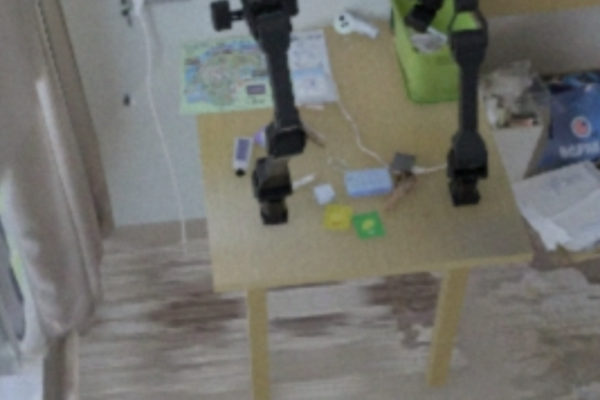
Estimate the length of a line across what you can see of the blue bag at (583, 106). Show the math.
Actual span ≈ 30.4 cm
Opposite edges: (581, 161), (585, 72)
Span in the image = √((585 - 581)² + (161 - 72)²) = 89 px
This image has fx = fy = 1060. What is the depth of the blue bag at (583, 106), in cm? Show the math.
Distance = focal length · actual span / span in the image = 1060 · 30.4 / 89 = 362.1 cm
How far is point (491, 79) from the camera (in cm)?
342.3
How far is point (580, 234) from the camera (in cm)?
335.4
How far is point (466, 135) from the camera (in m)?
2.459
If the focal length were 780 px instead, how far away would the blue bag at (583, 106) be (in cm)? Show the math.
Distance = focal length · actual span / span in the image = 780 · 30.4 / 89 = 266.4 cm
